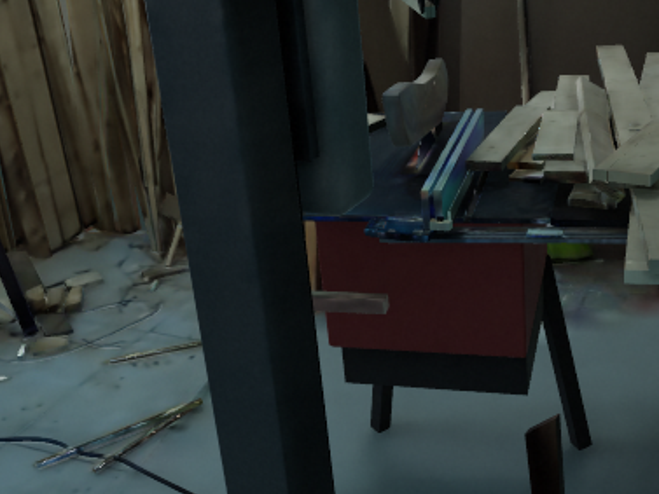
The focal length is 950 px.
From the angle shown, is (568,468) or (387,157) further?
(568,468)

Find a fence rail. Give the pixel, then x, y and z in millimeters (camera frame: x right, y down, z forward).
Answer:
(577, 234), at (352, -17, 1350)

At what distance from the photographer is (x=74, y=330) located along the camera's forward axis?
2957 millimetres

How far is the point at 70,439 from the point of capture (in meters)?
2.404

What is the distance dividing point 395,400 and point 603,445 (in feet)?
1.712

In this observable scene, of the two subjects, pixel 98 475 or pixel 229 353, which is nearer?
pixel 229 353

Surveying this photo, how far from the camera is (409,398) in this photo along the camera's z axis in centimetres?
241.4

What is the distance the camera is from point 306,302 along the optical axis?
115.2cm

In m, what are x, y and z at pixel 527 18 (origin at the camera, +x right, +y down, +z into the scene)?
(0.614, -0.712, 2.945)

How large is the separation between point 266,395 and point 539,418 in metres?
1.312

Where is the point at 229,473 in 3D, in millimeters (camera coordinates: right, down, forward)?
(-126, 287, 1215)

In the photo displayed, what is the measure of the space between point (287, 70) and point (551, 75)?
2.098 m

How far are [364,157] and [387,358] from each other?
2.165 ft

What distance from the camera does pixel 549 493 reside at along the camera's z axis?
1554mm

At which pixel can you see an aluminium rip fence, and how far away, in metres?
(436, 189), 1.365 metres

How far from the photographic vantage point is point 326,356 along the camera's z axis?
2.651 meters

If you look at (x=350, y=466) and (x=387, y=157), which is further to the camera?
(x=350, y=466)

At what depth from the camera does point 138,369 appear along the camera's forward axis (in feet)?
8.840

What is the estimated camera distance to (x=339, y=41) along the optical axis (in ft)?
3.532
